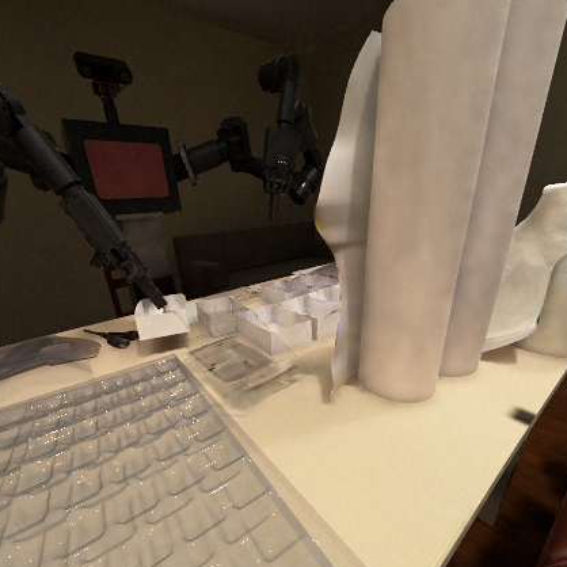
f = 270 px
Say which is nearer to the lens: the clear plastic packaging at <276, 356> or the white paper box at <172, 323>. Tell me briefly.

Looks like the clear plastic packaging.

Determine whether the off-white roll at <437, 69> or pixel <514, 7> is closer to the camera. Tell me briefly.

Going with the off-white roll at <437, 69>.

How far back from the lens is pixel <440, 309> in centimeters? Tell me briefly.

Somewhere near 27.9 cm.

